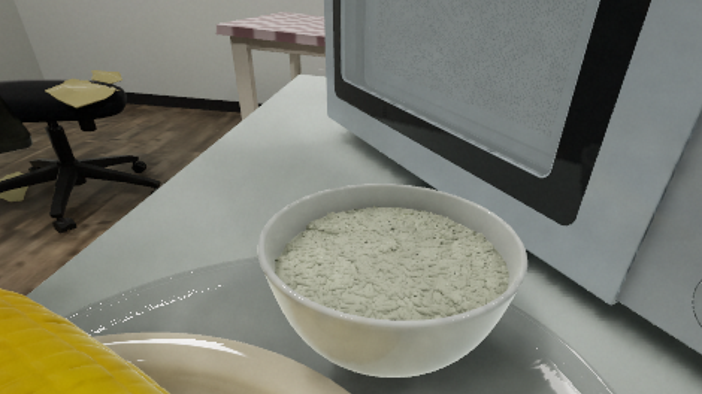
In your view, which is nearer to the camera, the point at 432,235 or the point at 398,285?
the point at 398,285

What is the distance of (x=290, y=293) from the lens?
0.12 m

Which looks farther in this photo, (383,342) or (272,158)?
(272,158)

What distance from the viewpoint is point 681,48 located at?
0.443 feet

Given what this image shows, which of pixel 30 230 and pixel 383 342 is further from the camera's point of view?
pixel 30 230

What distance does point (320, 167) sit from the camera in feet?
1.23

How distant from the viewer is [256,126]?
18.82 inches

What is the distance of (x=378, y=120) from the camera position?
0.36 metres

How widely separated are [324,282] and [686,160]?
0.493 feet

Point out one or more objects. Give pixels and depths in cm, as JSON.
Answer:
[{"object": "white bowl", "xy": [341, 338], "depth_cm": 11.7}]

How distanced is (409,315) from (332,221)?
0.07 metres

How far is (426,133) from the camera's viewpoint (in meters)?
0.30

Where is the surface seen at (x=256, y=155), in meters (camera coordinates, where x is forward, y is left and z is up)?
(0.395, 0.079, 0.034)

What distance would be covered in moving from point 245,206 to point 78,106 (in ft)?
5.31

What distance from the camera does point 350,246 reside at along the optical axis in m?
0.16

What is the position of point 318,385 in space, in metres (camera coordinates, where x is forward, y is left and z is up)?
(0.132, 0.010, -0.064)

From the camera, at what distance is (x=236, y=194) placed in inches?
12.64

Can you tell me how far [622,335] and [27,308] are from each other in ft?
0.76
